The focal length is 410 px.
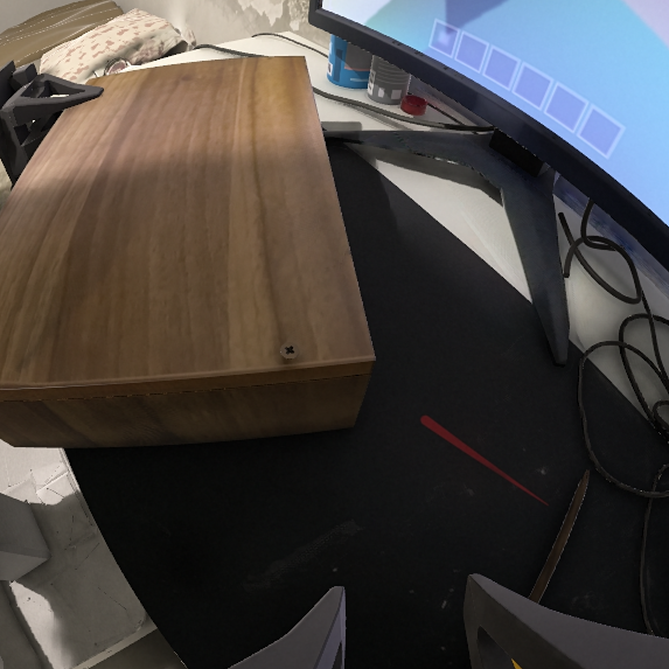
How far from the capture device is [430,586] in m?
0.172

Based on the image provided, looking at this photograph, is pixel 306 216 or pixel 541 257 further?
pixel 541 257

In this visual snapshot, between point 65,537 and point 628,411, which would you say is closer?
point 628,411

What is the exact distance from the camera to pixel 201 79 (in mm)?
271

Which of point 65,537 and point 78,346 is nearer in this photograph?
point 78,346

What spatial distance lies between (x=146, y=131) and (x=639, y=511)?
1.325 feet

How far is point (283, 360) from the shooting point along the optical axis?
0.487 ft

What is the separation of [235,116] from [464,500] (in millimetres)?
273

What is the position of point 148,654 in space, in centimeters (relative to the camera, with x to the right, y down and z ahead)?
(-42.7, 70.8, 64.7)

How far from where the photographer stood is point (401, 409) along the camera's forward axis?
0.224 meters

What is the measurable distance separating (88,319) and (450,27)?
0.313 meters

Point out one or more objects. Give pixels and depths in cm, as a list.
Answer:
- black cord (417, 120): 36.4 cm
- brown wooden board (325, 402): 17.8 cm
- brown wooden box (150, 234): 17.7 cm

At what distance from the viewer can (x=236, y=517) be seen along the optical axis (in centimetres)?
18.6

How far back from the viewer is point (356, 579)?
173mm

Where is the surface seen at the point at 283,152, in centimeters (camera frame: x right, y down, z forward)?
(-3.1, -10.4, 21.8)

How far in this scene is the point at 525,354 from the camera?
0.248 meters

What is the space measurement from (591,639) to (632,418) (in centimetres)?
25.3

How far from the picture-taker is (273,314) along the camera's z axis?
15.9 centimetres
